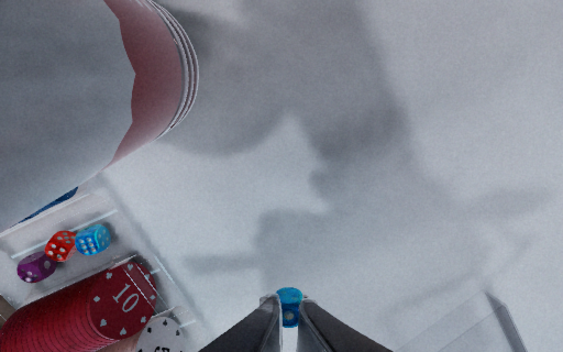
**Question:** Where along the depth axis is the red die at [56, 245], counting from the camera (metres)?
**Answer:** 0.164 m

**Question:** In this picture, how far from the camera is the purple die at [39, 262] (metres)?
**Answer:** 0.168 m

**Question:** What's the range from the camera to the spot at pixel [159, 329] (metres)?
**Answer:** 0.184 m

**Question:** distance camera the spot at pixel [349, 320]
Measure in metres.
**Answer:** 0.206 m

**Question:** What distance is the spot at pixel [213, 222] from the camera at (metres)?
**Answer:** 0.179 m

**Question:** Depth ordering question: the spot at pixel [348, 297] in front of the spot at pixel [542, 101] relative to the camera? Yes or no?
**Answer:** No

